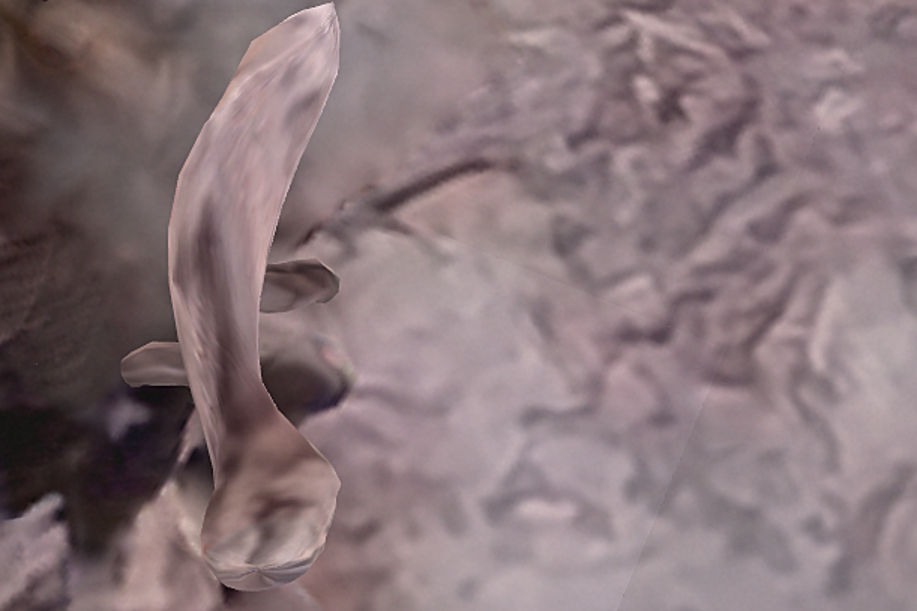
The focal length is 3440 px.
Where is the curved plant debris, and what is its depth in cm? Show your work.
Location: (212, 278)
Endpoints: (231, 78), (231, 588)
Apparent span = 588 - 78 = 510 px
True span ≈ 12.5 cm
Depth = focal length × true span / apparent span = 3440 × 12.5 / 510 = 84.3 cm
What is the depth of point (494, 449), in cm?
88.1
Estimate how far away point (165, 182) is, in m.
0.91
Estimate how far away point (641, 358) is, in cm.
89.9
